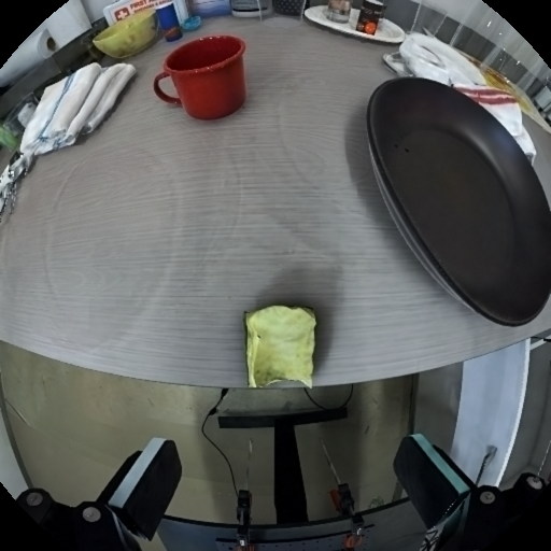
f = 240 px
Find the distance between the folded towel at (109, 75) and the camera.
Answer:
about 8.3 inches
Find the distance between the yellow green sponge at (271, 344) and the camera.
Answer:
about 6.8 inches
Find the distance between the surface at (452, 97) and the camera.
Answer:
about 7.7 inches
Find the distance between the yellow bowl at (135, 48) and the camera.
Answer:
about 10.3 inches
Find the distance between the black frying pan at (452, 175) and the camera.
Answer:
about 8.5 inches
